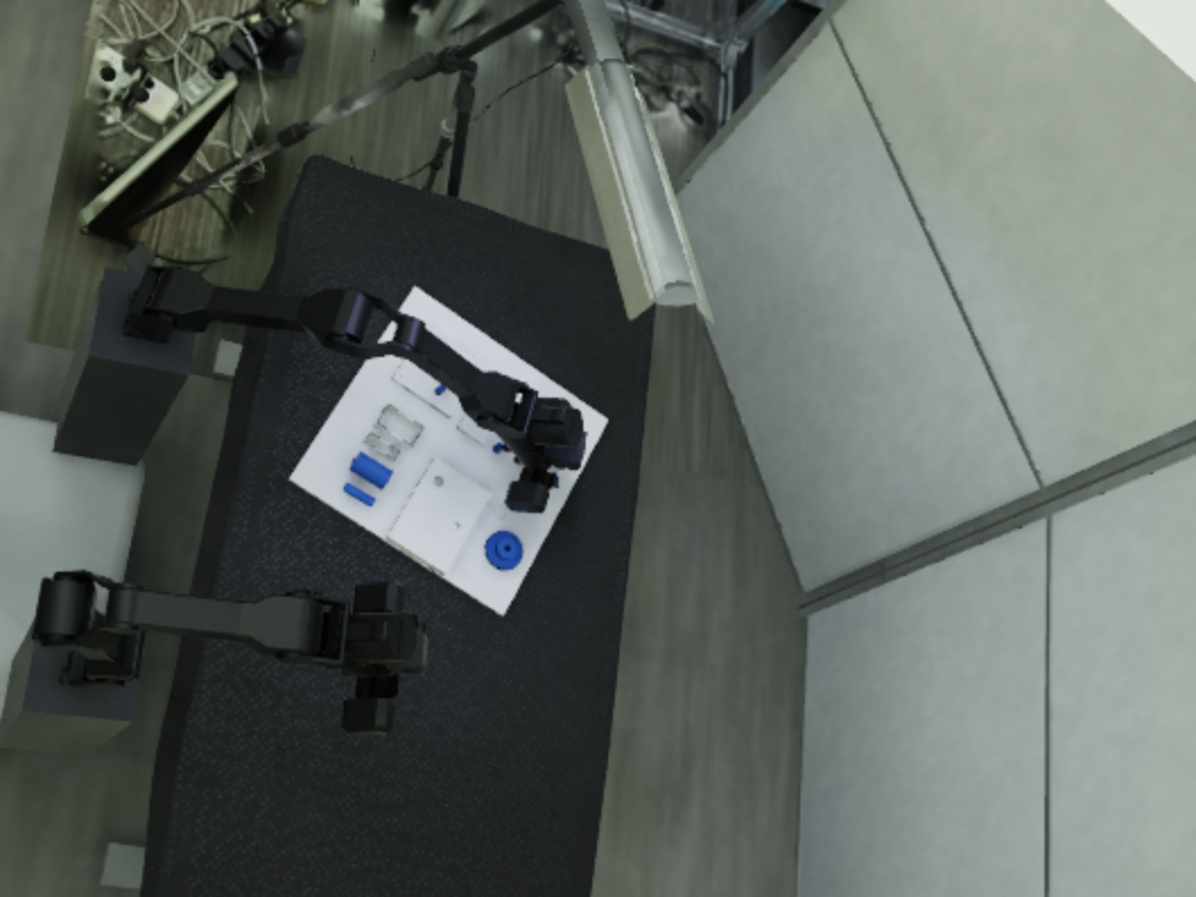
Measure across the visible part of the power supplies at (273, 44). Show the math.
Physical size ≈ 18.9 cm
Endpoints: (221, 51), (307, 41)
Size in pixels = √((307 − 221)² + (51 − 41)²) = 87 px
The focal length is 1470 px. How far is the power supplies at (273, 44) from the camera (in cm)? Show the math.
Depth = focal length × physical size ÷ size in pixels = 1470 × 18.9 ÷ 87 = 319.3 cm
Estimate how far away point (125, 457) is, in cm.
253.2
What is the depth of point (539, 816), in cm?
217.9
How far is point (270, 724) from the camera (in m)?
2.045
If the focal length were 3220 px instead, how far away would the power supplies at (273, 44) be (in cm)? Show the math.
Depth = focal length × physical size ÷ size in pixels = 3220 × 18.9 ÷ 87 = 699.5 cm
